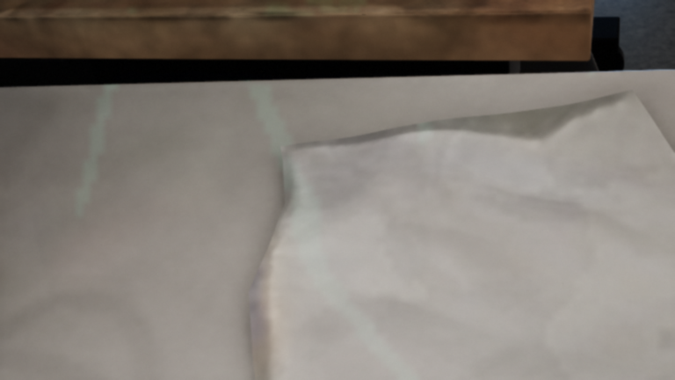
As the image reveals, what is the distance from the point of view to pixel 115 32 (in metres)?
0.52

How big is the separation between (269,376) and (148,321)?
0.147 feet

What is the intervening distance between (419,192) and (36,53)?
0.31 m

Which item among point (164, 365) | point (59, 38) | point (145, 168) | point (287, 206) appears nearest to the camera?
point (164, 365)

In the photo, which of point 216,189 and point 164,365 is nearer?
point 164,365

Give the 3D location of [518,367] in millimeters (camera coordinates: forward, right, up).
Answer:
(250, 44, -43)

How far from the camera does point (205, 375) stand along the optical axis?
270 mm

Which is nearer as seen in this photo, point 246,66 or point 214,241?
point 214,241

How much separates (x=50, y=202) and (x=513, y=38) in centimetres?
23.3

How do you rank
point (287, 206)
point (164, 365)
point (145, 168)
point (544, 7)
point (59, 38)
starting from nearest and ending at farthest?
point (164, 365)
point (287, 206)
point (145, 168)
point (544, 7)
point (59, 38)

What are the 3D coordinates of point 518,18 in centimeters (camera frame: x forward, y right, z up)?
(46.1, 8.2, 7.7)

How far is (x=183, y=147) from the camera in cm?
34.6

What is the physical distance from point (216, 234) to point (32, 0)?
28.2 cm

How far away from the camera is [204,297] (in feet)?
0.96

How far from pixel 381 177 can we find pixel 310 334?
0.203 ft

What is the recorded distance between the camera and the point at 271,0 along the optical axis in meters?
0.50

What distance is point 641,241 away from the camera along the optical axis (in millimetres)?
276

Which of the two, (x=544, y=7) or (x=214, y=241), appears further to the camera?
(x=544, y=7)

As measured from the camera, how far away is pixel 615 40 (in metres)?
1.66

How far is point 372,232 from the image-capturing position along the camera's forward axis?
29.5cm

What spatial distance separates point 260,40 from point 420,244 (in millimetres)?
240

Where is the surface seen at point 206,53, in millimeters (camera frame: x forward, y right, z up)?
(515, -66, 69)

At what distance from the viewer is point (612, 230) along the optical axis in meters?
0.28
